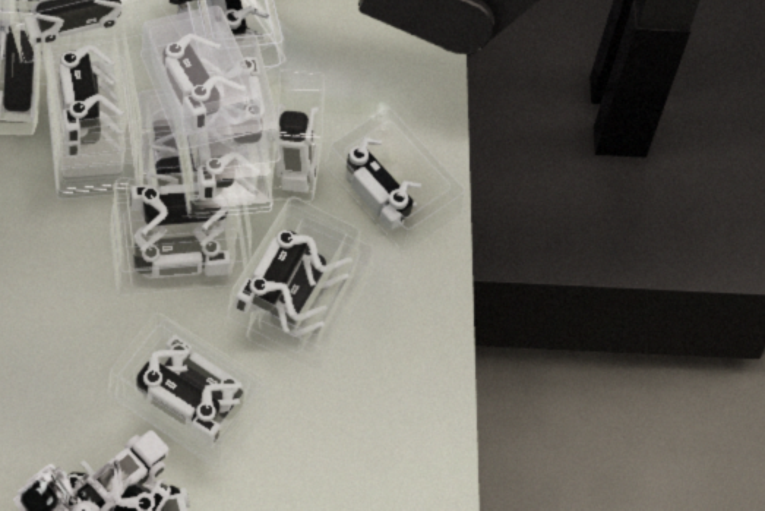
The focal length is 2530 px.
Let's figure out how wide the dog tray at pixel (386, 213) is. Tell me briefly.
Measured across, the dog tray at pixel (386, 213) comes to 0.11 m.
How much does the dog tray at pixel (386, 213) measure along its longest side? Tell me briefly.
Physically, the dog tray at pixel (386, 213) is about 0.17 m in length.
